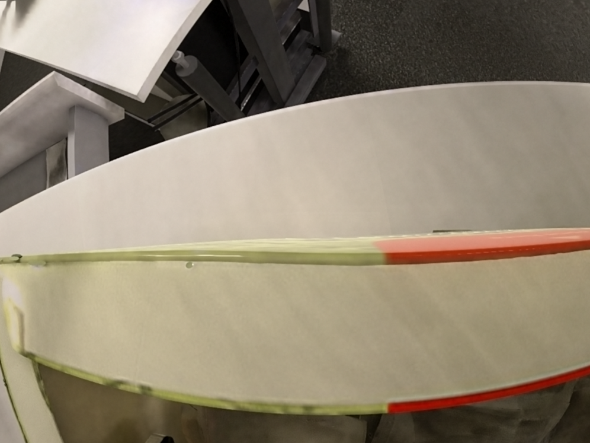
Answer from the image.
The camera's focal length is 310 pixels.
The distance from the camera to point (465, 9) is 39 inches.
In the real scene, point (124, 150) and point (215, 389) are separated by 54 inches, point to point.
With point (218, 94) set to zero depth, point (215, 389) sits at -20 inches.
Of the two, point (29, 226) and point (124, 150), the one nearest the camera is point (29, 226).
